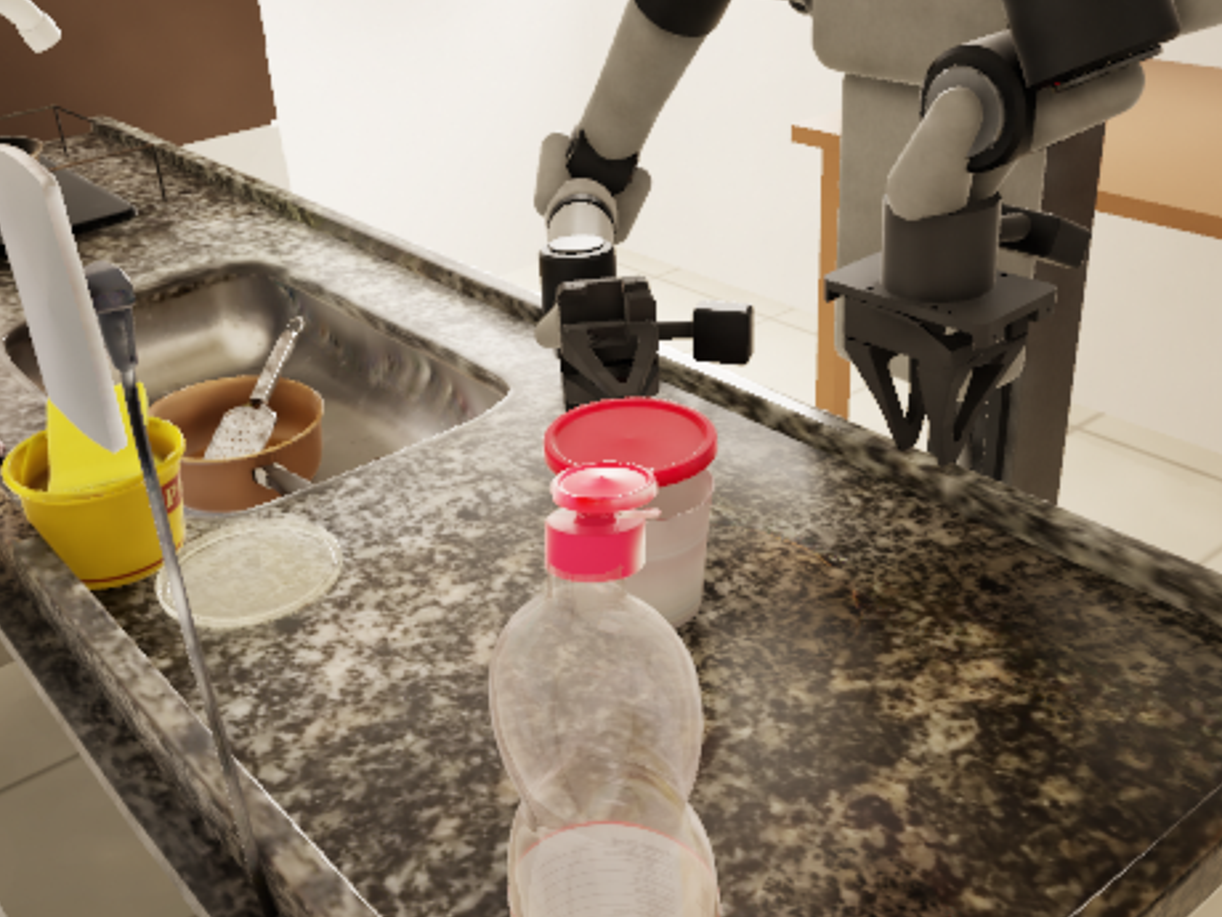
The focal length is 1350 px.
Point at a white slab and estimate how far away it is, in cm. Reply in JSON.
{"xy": [54, 314], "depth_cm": 57.0}
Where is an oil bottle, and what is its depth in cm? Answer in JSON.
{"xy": [617, 790], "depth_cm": 45.1}
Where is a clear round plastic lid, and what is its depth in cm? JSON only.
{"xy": [245, 586], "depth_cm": 94.5}
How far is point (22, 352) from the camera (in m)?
1.43
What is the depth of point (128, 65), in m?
2.18
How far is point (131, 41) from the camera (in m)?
2.17
